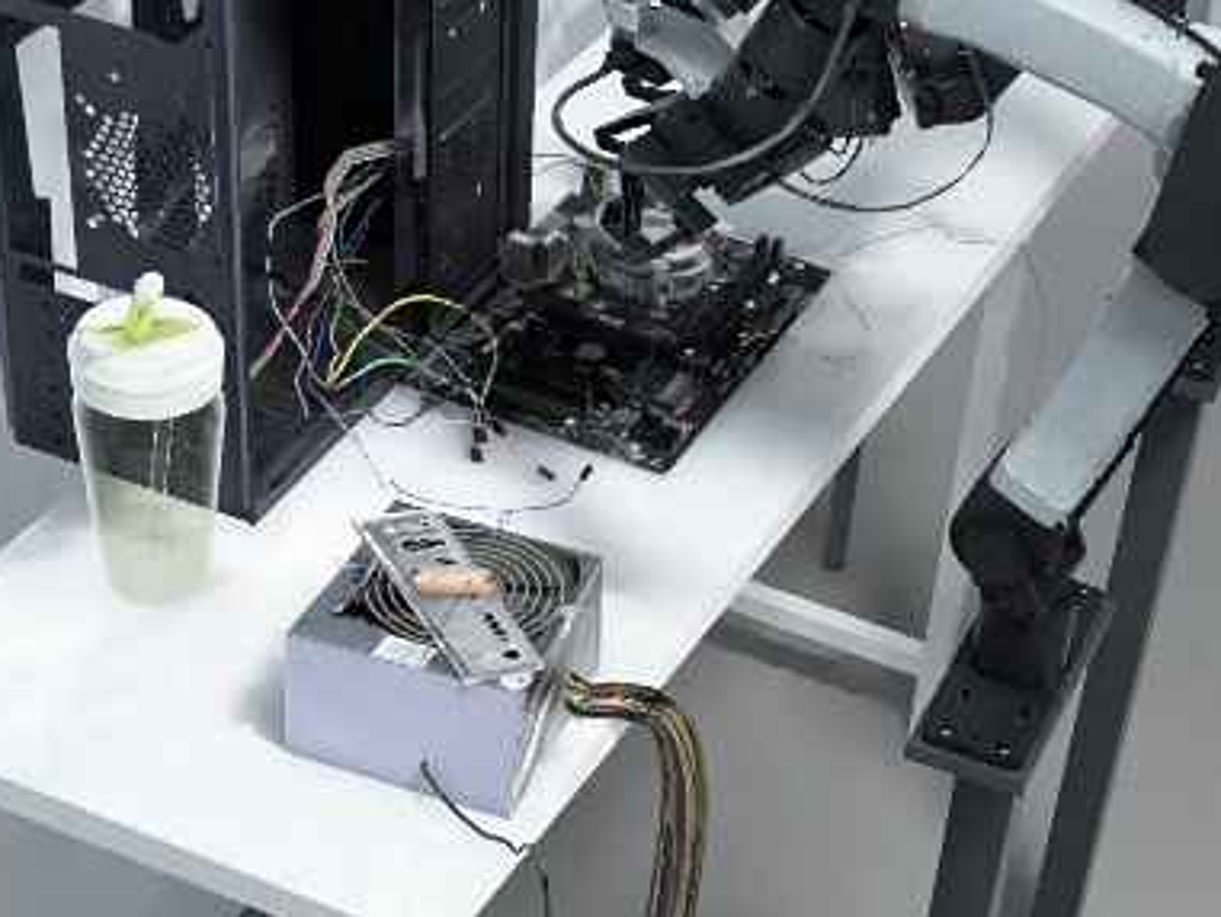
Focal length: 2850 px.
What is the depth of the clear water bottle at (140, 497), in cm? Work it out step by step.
Physical size: about 7.4 cm
Edge pixels: (89, 499), (217, 496)
Size in the image = sqrt((217 - 89)^2 + (499 - 496)^2) = 128 px
Distance from the camera = focal length * physical size / size in the image = 2850 * 7.4 / 128 = 164.8 cm
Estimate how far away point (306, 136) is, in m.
2.093
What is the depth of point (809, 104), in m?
1.591
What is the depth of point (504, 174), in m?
2.074
